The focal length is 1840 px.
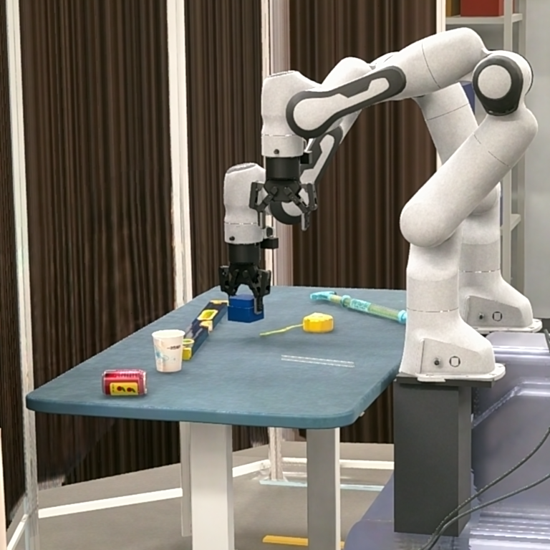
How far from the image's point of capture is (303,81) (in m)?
3.894

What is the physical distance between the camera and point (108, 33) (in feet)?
16.018

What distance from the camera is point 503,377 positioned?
4.045 metres

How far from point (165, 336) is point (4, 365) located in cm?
76.7

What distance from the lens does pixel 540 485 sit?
159.23 inches

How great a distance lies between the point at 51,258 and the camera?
4.874 m

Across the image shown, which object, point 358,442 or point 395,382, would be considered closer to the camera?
point 395,382

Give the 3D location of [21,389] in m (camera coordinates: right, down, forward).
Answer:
(-0.669, 0.302, 4.856)

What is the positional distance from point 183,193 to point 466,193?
143.8cm

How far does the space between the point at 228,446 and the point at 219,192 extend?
5.155 ft

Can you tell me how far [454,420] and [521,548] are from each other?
0.317 meters

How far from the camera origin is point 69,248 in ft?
16.081

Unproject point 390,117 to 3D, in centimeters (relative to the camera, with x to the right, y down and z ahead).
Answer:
(34.9, -47.4, 554.6)

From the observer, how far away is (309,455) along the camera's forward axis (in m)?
4.854

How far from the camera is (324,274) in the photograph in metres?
5.657

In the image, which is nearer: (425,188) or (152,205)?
(425,188)
